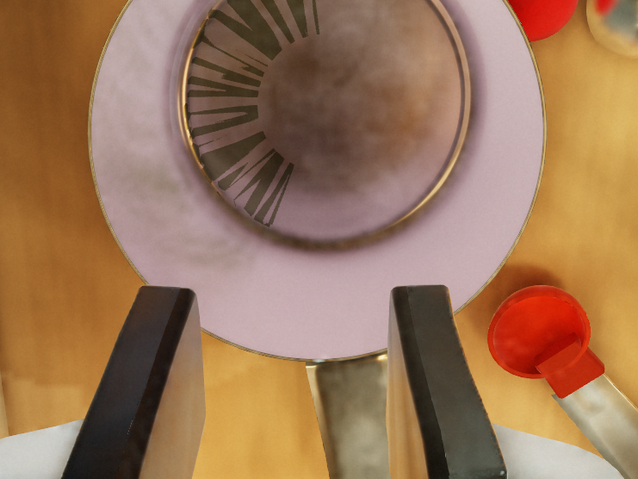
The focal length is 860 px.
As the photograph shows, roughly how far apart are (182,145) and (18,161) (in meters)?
0.040

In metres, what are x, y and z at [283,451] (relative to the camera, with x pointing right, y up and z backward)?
(-0.010, -0.058, -0.235)

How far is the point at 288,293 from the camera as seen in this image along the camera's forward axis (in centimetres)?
19.5

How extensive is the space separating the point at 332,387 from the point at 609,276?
3.19 inches

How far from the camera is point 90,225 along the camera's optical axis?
8.36 inches

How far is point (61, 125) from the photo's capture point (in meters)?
0.203

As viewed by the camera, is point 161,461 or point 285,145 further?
point 285,145

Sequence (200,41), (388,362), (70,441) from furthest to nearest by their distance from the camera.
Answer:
(200,41) > (388,362) > (70,441)

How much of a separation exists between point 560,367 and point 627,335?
2.3 cm

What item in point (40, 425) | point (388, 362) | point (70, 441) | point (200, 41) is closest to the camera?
point (70, 441)

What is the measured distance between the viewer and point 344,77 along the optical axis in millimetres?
197

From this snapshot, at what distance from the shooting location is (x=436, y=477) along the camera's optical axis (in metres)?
0.072

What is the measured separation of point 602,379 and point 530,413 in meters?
0.024

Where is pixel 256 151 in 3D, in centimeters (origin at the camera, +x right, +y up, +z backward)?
(-1.5, 2.1, -20.4)

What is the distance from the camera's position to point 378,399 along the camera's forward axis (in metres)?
0.180

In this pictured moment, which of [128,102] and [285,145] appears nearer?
[128,102]

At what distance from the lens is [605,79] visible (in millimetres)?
196

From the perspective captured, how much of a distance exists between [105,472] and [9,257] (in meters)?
0.156

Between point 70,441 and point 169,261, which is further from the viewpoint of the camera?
point 169,261

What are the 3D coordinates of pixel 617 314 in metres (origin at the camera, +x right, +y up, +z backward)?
(0.076, -0.019, -0.217)

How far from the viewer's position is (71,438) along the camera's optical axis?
8.1 centimetres

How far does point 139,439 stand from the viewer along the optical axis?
76 mm
